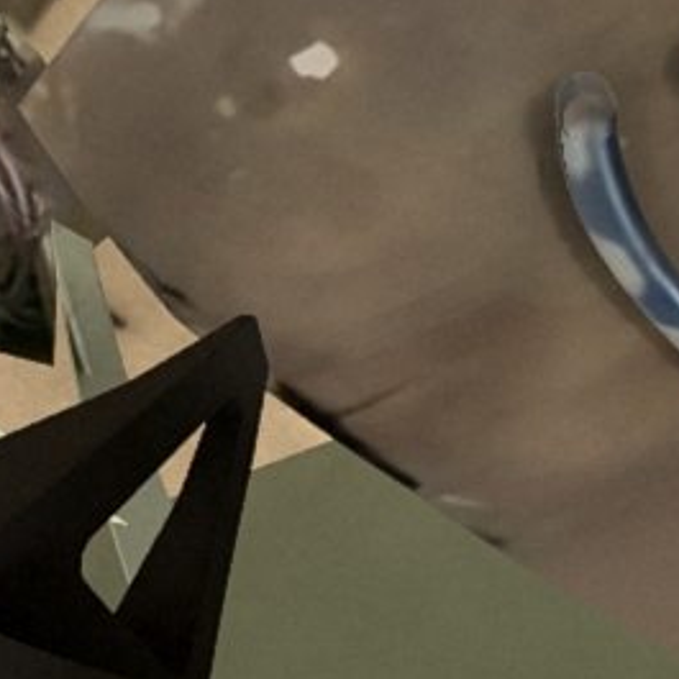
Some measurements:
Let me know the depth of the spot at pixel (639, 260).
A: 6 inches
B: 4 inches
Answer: A
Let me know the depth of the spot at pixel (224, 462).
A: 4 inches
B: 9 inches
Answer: A
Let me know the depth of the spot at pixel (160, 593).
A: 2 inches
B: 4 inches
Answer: B
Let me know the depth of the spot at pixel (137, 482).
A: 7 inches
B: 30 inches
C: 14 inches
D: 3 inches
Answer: D
